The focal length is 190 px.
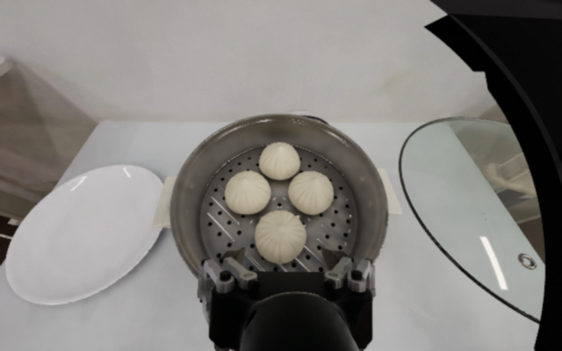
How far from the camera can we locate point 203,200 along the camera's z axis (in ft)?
1.104

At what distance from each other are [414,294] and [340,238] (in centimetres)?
24.6

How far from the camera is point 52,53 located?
46.7cm

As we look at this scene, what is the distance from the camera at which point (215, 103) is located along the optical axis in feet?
1.956

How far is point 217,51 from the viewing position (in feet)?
1.542

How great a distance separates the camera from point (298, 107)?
617 mm

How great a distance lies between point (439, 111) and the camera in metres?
0.645

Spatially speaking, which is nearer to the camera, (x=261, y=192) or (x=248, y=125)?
(x=261, y=192)

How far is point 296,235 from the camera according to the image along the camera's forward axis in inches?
10.49

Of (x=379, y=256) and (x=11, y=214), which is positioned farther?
(x=11, y=214)

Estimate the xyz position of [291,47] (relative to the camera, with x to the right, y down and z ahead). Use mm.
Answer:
(27, -313, 467)

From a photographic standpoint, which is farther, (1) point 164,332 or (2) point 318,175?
(1) point 164,332

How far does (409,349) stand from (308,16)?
68.8 cm

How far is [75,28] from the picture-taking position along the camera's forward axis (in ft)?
1.391

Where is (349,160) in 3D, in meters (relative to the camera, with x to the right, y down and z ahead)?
(0.121, -0.027, 0.340)

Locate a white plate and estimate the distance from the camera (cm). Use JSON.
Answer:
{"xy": [90, 229], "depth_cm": 43.8}

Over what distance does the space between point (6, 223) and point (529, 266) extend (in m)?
2.212

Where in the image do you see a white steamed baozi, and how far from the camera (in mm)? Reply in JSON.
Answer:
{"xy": [305, 188], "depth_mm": 302}

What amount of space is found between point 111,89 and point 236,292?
0.711 m
